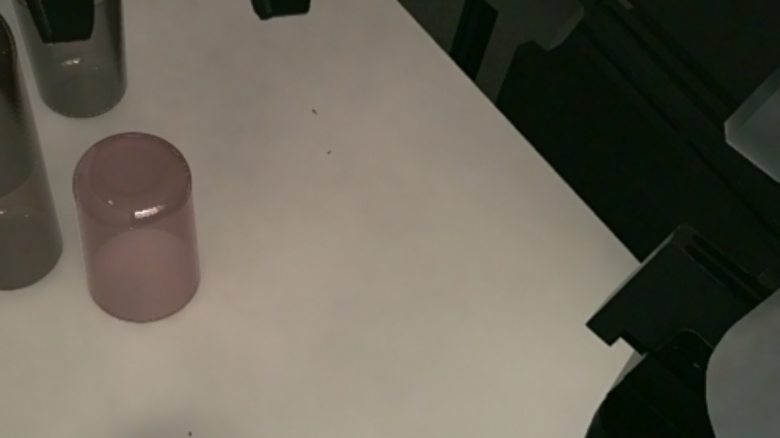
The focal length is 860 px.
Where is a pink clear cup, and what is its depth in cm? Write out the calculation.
Location: (121, 250)
Endpoints: (78, 233), (196, 221)
Apparent span = √((196 - 78)² + (233 - 221)²) = 119 px
Real span ≈ 6.3 cm
Depth = focal length × real span / apparent span = 860 × 6.3 / 119 = 45.5 cm
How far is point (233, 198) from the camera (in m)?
0.57
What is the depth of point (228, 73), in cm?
63.1
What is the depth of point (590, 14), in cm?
64.7
